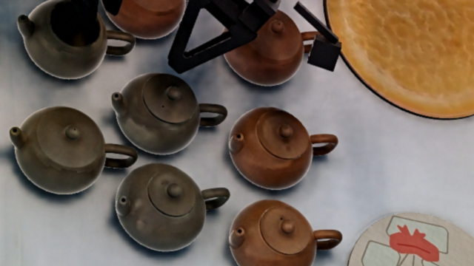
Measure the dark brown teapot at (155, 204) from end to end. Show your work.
True size: about 8.2 cm
Endpoints: (117, 188), (203, 224)
Size in pixels = sqrt((203 - 117)^2 + (224 - 188)^2) = 93 px
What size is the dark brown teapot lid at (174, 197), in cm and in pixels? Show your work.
True size: about 4.5 cm
Endpoints: (153, 175), (189, 212)
Size in pixels = sqrt((189 - 153)^2 + (212 - 175)^2) = 52 px
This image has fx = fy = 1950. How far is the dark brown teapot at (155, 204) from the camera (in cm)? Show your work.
Depth = focal length * true size / size in pixels = 1950 * 8.2 / 93 = 171.9 cm
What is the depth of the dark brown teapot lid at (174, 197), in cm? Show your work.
Depth = focal length * true size / size in pixels = 1950 * 4.5 / 52 = 168.8 cm
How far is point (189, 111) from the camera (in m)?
1.749
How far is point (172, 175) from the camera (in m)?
1.714
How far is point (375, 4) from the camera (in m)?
1.962
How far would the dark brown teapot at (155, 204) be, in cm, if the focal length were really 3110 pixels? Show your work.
Depth = focal length * true size / size in pixels = 3110 * 8.2 / 93 = 274.2 cm
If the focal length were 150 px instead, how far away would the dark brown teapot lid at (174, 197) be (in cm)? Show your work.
Depth = focal length * true size / size in pixels = 150 * 4.5 / 52 = 13.0 cm
